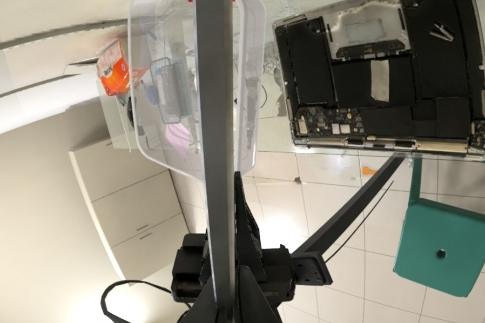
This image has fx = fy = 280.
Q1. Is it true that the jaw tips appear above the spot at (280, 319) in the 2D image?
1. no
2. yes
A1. 2

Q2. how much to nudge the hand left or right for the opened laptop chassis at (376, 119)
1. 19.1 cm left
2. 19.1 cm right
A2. 2

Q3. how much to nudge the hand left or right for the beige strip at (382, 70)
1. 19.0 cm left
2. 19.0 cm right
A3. 2

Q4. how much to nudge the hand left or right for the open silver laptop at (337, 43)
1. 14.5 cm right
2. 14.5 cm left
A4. 1

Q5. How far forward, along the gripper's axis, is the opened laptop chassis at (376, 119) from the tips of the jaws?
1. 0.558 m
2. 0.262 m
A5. 2

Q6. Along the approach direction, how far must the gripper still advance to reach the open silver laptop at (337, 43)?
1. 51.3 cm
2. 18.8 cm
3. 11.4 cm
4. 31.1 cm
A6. 4

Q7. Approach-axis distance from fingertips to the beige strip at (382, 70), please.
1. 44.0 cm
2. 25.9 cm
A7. 2

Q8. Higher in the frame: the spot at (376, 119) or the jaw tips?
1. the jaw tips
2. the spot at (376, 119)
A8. 2

